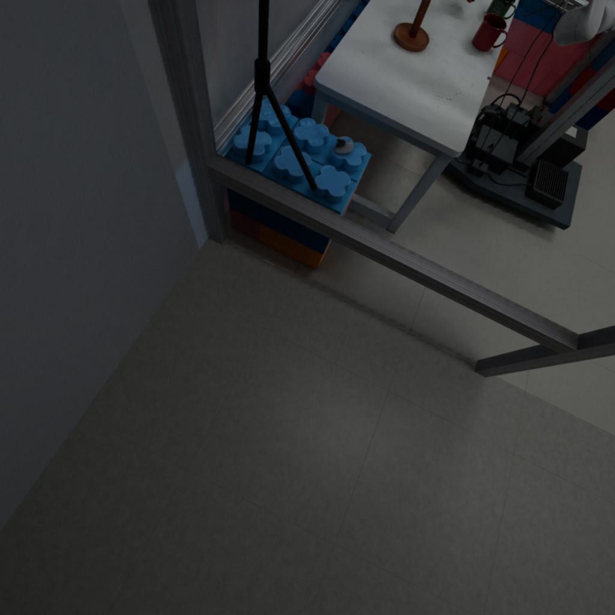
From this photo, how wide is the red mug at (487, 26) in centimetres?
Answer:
The red mug at (487, 26) is roughly 13 centimeters across.
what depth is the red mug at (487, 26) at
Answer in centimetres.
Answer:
From the lens, the red mug at (487, 26) is about 126 centimeters away.
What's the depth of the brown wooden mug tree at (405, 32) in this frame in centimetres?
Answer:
The distance from the camera to the brown wooden mug tree at (405, 32) is 127 centimeters.
